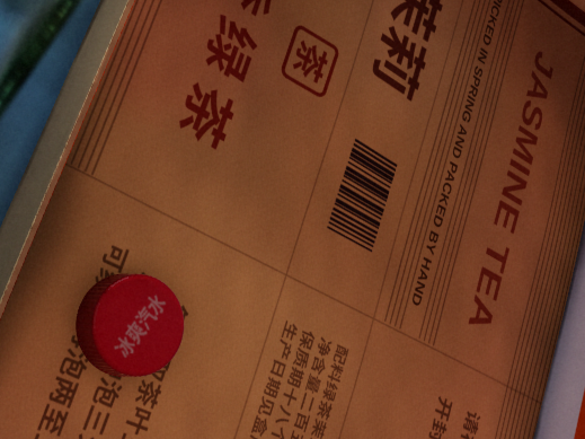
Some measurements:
**Question:** how wide would u say the red bottle cap located at (127, 305) is
**Answer:** 3.2 centimeters

**Question:** What's the distance from my viewpoint to the red bottle cap located at (127, 305)?
**Answer:** 26.8 centimeters

